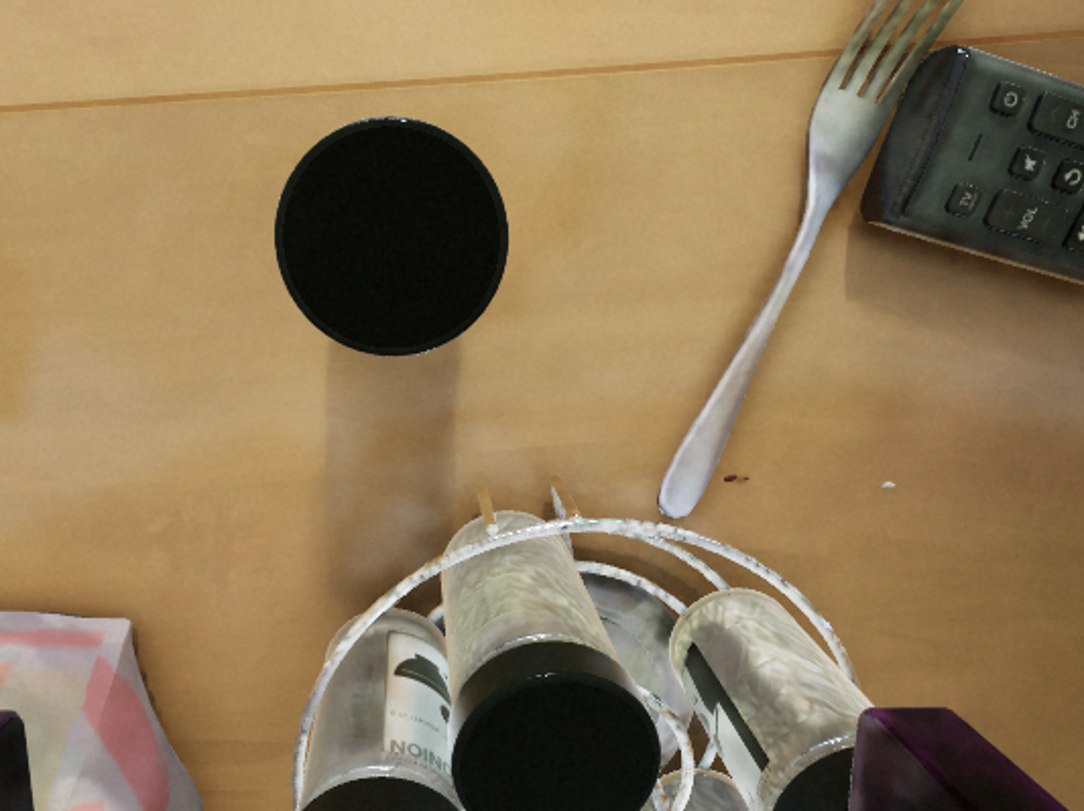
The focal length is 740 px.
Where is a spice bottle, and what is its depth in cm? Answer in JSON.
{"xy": [759, 728], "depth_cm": 19.2}
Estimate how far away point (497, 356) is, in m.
0.240
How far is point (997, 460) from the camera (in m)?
0.254
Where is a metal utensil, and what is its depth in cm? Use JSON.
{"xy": [832, 125], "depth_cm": 22.3}
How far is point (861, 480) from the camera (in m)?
0.254
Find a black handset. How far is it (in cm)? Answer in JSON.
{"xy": [977, 159], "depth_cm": 20.5}
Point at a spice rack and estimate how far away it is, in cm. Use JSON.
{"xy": [623, 525], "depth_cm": 20.5}
